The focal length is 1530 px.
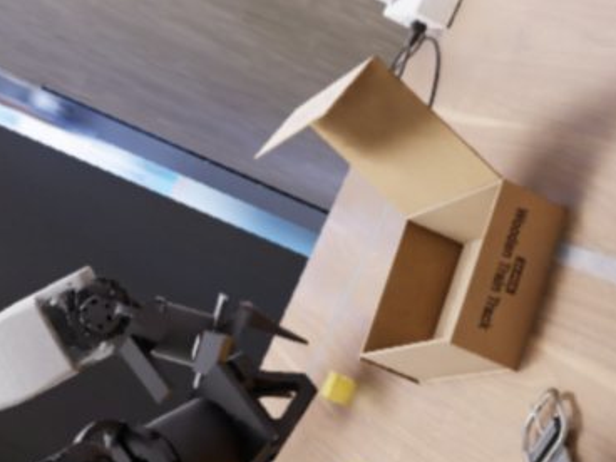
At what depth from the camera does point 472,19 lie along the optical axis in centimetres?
175.1

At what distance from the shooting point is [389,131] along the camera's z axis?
1.344m

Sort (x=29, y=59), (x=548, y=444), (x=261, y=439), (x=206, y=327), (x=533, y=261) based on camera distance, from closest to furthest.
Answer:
(x=261, y=439)
(x=548, y=444)
(x=533, y=261)
(x=206, y=327)
(x=29, y=59)

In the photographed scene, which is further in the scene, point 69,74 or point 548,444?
point 69,74

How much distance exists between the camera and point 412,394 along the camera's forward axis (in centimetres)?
145.3

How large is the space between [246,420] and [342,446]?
1.850 feet

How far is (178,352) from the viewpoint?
5.168 ft

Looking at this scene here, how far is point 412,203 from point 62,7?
175.7cm

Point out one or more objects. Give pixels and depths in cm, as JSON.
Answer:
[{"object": "cardboard box", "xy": [444, 322], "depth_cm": 144.4}]

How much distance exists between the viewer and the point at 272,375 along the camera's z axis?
3.606 ft

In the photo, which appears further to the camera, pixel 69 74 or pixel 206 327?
pixel 69 74

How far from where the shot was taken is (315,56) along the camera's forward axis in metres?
3.159

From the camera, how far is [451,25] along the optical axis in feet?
5.965

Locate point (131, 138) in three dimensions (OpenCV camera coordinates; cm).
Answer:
(-35.8, -18.8, 309.3)

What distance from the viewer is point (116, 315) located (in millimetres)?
1552

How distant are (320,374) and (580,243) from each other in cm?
55.6

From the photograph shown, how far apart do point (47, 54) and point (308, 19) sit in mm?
536

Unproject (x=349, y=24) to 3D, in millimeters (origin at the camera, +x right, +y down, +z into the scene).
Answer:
(84, -425, 3166)
